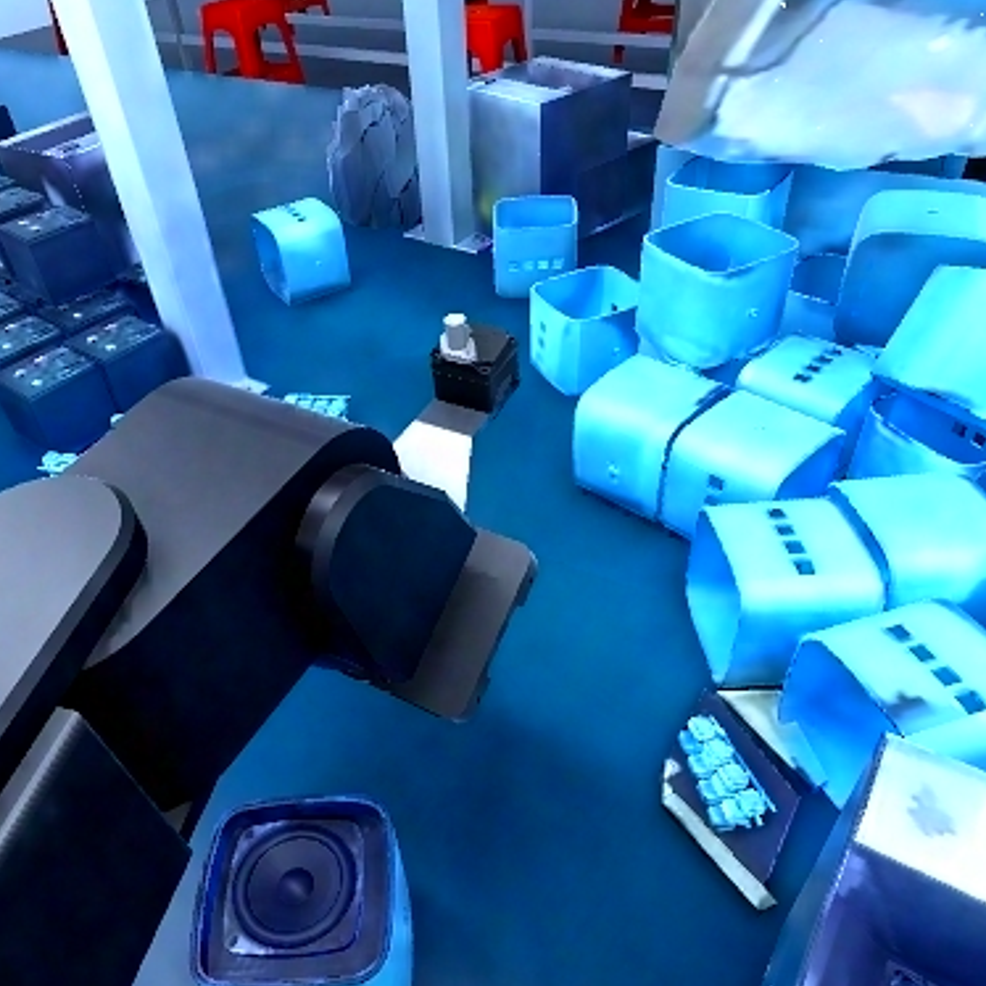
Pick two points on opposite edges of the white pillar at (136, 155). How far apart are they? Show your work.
Actual size ≈ 5.5 cm
Edge pixels: (108, 165), (181, 141)
Size in the image = √((181 - 108)² + (165 - 141)²) = 77 px
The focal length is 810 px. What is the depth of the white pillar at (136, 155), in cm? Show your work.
Distance = focal length · actual size / size in the image = 810 · 5.5 / 77 = 57.9 cm
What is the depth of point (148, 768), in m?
0.181
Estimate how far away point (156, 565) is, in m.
0.170
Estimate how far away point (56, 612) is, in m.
0.149
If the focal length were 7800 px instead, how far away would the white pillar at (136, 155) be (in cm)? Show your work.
Distance = focal length · actual size / size in the image = 7800 · 5.5 / 77 = 557.1 cm
